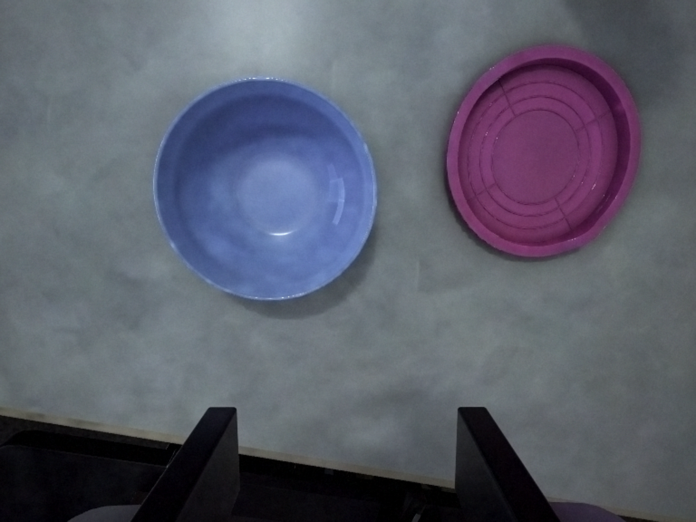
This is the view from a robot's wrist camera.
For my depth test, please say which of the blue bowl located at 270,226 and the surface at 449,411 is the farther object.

The surface at 449,411

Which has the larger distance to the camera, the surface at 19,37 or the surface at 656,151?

The surface at 656,151

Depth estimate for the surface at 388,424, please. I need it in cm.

39.0 cm

